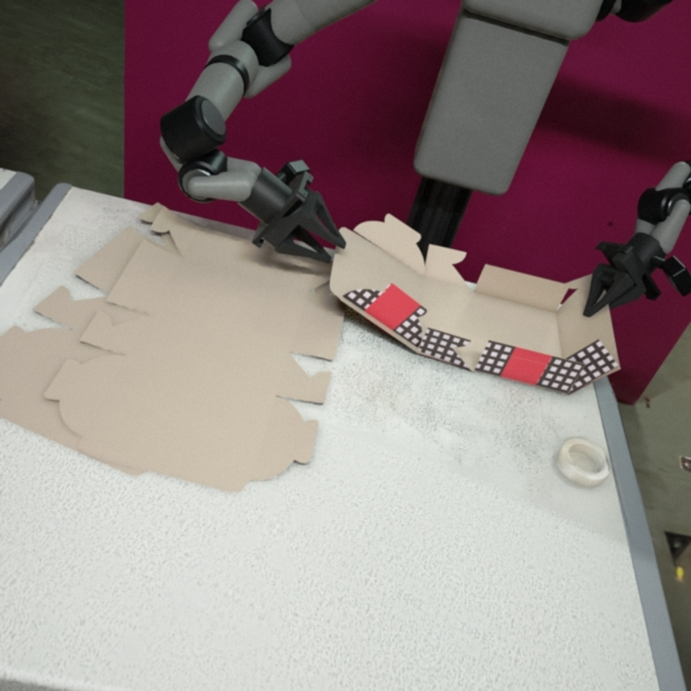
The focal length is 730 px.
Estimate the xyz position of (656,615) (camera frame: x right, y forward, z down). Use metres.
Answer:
(0.323, 0.762, 0.280)

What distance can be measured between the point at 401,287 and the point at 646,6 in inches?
20.49

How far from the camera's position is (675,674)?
0.716m

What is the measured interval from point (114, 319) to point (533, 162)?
4.259 ft

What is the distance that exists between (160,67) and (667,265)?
131.1cm

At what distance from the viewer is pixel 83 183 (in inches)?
102.07

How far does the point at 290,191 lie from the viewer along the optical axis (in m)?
0.940

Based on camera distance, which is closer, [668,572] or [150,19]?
[150,19]

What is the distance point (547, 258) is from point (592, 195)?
0.215m

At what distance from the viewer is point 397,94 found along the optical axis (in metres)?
1.775

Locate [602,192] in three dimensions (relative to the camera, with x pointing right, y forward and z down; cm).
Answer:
(66.4, 189.8, -39.5)

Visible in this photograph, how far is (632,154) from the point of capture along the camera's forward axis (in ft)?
5.986

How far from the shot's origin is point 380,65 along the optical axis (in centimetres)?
173.3

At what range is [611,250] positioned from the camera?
106.8 cm

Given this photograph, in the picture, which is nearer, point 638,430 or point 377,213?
point 377,213

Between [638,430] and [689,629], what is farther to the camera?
[638,430]

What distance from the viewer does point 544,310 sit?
1114 mm
